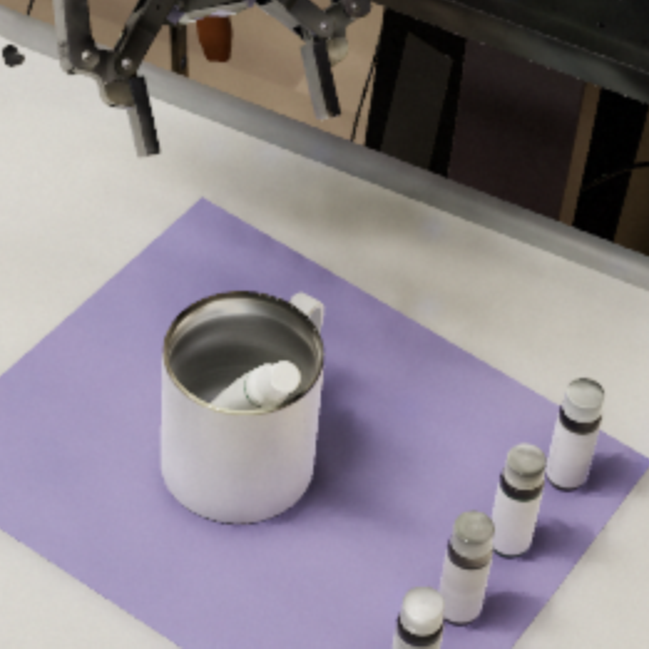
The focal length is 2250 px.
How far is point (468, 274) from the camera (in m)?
1.378
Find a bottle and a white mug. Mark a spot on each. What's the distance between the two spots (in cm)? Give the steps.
Bottle: pixel (523, 515), depth ≈ 120.7 cm
White mug: pixel (247, 331), depth ≈ 123.2 cm
Gap across the image ≈ 18.0 cm
Depth gap = 123.2 - 120.7 = 2.5 cm
Total distance = √(gap across the image² + depth gap²) = √(18.0² + 2.5²) = 18.2 cm
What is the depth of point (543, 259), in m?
1.395
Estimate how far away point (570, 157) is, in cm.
154.2
